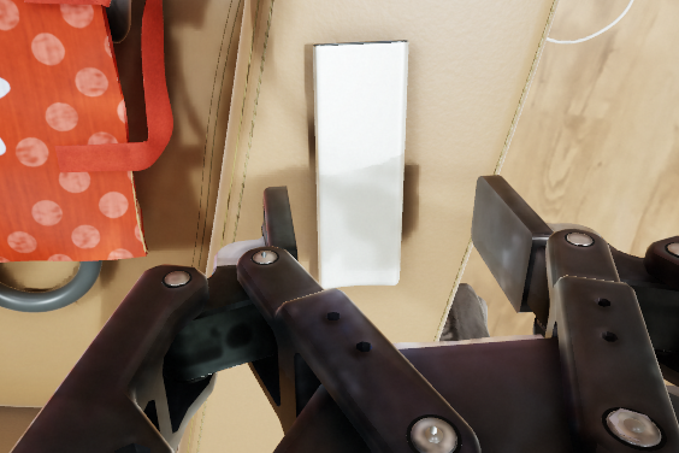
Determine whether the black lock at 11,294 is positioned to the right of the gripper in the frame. No
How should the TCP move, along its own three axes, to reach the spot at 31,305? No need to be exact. Left 22 cm, down 21 cm, forward 26 cm
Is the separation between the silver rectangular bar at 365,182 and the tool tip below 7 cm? Yes
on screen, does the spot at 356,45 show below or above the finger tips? Above
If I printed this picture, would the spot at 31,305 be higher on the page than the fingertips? No
